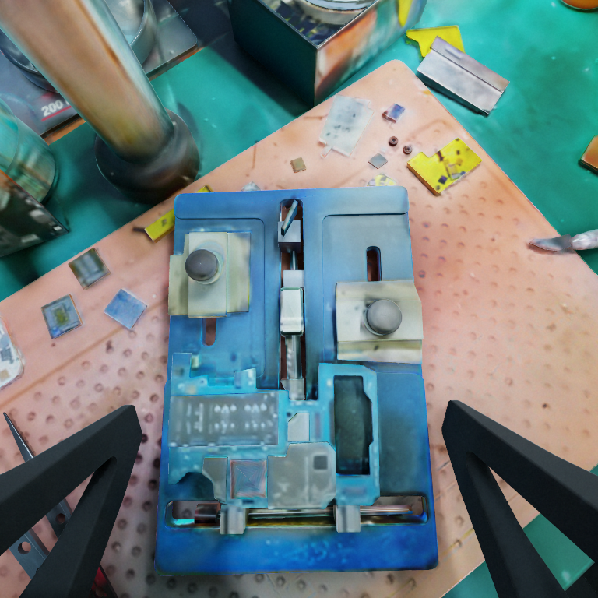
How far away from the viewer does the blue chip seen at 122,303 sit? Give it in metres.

0.126 metres

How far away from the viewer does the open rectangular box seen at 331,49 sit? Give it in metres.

0.124 metres

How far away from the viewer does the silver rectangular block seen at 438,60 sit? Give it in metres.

0.146 metres

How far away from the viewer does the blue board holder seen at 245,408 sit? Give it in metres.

0.104 metres

